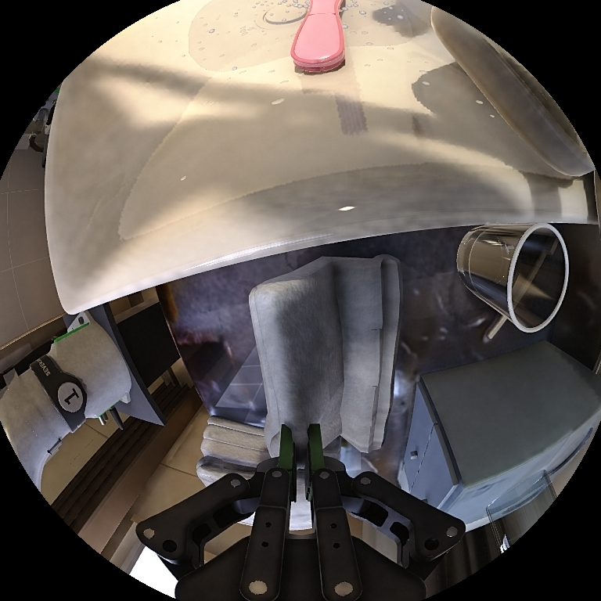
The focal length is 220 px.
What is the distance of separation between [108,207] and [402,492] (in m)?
0.201

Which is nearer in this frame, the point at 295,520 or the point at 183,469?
the point at 295,520

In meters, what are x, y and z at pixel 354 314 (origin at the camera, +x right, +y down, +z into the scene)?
(0.037, 0.010, 0.147)

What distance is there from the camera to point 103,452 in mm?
560

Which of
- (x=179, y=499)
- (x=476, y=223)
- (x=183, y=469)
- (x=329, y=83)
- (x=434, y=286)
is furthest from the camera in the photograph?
(x=183, y=469)

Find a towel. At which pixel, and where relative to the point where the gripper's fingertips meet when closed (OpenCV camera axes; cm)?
(314, 346), offset (0.8, -6.2, 0.0)

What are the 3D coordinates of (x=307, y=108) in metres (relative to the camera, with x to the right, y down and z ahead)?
(0.003, -0.086, 0.074)

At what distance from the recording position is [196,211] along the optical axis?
0.062 metres

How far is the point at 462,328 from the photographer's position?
185 mm

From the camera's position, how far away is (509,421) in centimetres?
10.6

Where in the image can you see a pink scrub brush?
[322, 53]

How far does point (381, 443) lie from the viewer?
0.617ft

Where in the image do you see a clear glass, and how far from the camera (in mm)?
[535,275], 111 mm

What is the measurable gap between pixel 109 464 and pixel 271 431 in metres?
1.017

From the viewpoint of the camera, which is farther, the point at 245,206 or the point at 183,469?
the point at 183,469

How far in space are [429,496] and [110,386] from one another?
42.7 centimetres

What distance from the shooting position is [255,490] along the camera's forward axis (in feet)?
0.246

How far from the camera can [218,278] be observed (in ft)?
0.691

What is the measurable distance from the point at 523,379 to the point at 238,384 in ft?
1.062

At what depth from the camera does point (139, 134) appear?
0.091 metres
